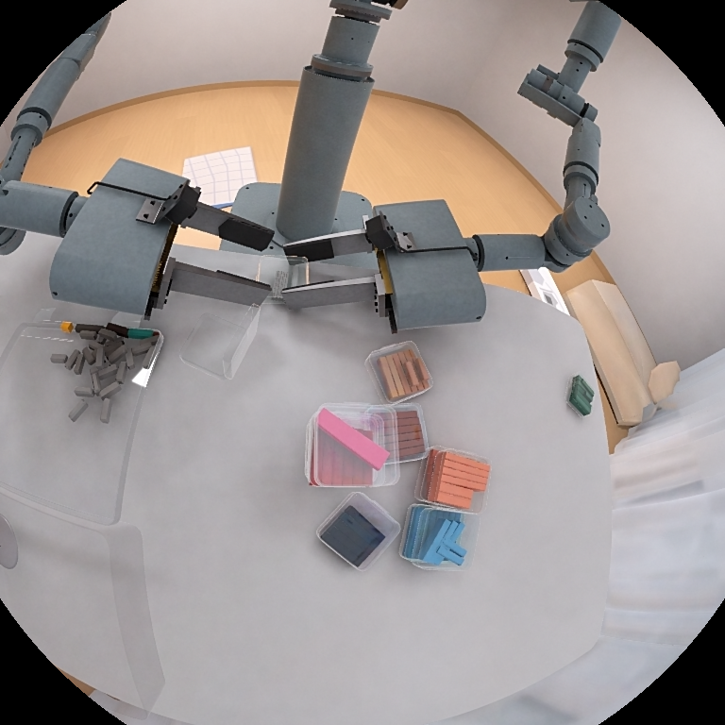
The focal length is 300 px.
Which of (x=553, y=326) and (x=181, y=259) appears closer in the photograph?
(x=181, y=259)

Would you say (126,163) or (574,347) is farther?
(574,347)

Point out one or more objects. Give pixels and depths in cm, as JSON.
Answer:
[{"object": "clear container", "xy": [222, 341], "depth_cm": 26.5}]

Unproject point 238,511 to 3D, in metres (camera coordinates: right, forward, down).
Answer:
(-0.103, 0.212, 0.124)

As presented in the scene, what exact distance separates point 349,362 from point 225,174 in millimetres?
1703

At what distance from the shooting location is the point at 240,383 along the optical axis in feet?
0.839

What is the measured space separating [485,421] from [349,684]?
0.318 metres

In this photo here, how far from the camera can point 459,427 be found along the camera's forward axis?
0.300 m

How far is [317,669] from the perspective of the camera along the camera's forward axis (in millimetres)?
163

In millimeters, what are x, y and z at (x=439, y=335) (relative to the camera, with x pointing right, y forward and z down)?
(90, 341, -32)

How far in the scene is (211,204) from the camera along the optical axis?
4.050 ft

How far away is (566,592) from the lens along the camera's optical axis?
24.6cm

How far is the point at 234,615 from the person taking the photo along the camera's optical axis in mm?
170

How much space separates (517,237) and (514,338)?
15.4 centimetres

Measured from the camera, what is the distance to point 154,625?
0.140 meters

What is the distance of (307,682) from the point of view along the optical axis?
0.154 metres

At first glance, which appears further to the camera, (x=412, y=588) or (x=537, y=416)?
(x=537, y=416)

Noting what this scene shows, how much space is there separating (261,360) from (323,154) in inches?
22.22
